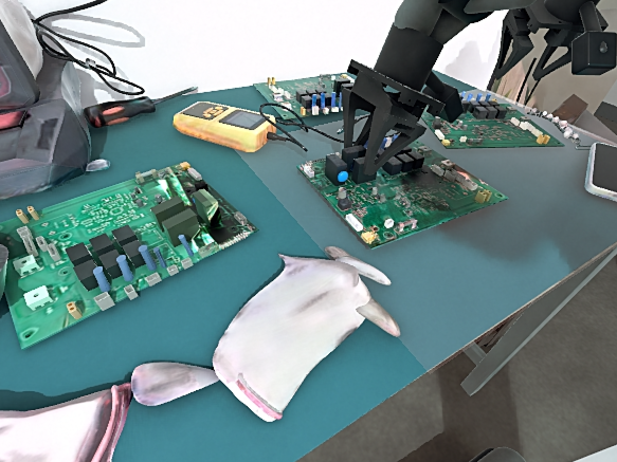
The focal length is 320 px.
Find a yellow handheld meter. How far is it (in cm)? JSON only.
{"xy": [202, 124], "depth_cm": 44.9}
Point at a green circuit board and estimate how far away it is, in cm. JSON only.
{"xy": [409, 180], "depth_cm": 40.4}
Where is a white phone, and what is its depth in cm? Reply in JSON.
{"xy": [609, 178], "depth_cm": 43.2}
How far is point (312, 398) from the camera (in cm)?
22.2
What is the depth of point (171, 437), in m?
0.201
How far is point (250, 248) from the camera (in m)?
0.320
